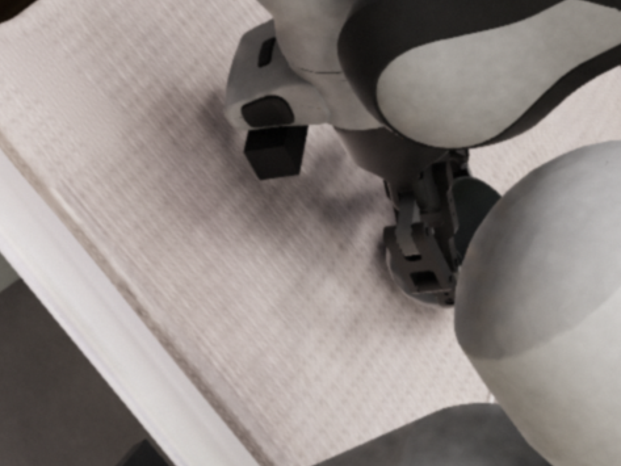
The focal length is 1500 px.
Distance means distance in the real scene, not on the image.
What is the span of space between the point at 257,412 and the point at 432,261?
0.13 m

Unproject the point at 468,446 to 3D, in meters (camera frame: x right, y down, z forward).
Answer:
(0.061, 0.083, 0.587)

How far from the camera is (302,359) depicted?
886 mm

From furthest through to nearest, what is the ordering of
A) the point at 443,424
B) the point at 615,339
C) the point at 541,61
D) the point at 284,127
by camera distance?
the point at 284,127, the point at 541,61, the point at 443,424, the point at 615,339

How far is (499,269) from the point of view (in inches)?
18.76

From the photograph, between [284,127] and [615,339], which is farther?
[284,127]

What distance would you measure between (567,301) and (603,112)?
2.683ft

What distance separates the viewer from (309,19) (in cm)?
77.0

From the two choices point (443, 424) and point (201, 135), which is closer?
point (443, 424)

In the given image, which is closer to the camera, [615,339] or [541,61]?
[615,339]

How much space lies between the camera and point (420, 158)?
854 millimetres

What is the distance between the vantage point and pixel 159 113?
89.0cm

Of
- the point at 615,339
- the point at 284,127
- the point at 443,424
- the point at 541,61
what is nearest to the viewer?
the point at 615,339

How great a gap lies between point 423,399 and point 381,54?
0.34 meters

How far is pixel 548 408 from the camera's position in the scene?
475 mm

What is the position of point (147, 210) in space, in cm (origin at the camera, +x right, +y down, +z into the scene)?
(-9.3, -1.3, 85.1)

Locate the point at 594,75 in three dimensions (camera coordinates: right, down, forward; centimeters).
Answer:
(12.4, -6.9, 66.3)

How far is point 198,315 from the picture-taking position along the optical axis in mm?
844

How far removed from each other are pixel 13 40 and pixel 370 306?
0.28m

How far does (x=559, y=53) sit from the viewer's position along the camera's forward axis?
649 millimetres

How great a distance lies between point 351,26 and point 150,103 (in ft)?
0.79

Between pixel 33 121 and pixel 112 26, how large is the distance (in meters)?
0.10

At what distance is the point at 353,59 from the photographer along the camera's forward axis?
683 millimetres
